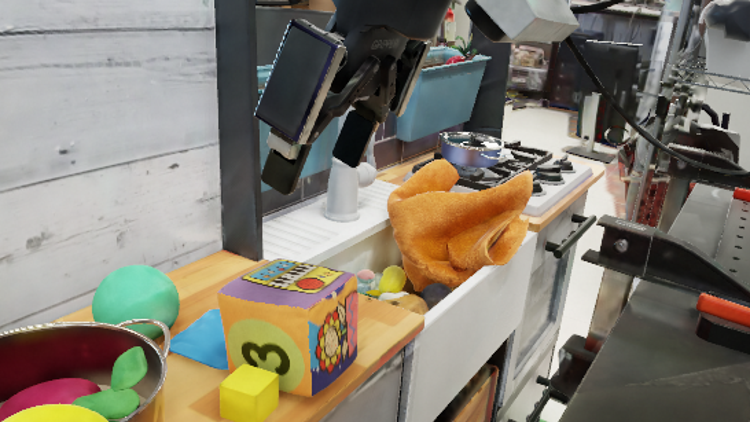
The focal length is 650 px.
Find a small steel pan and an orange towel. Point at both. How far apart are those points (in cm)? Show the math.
Small steel pan: at (456, 158), depth ≈ 98.0 cm
Orange towel: at (447, 220), depth ≈ 80.5 cm
Gap in the image plane ≈ 10.2 cm
Depth gap = 98.0 − 80.5 = 17.5 cm
Straight-line distance = √(gap in the image plane² + depth gap²) = √(10.2² + 17.5²) = 20.3 cm
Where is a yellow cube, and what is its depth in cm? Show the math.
Position in the image: (236, 395)
Opposite edges: (219, 385), (278, 405)
Apparent size = √((278 − 219)² + (405 − 385)²) = 62 px
Real size ≈ 4.6 cm
Distance from the camera = focal length × real size / apparent size = 650 × 4.6 / 62 = 48.2 cm
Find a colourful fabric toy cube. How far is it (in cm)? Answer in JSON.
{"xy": [320, 316], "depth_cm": 46.5}
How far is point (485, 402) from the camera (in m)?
0.95
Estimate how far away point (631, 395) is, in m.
0.30
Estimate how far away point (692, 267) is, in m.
0.37
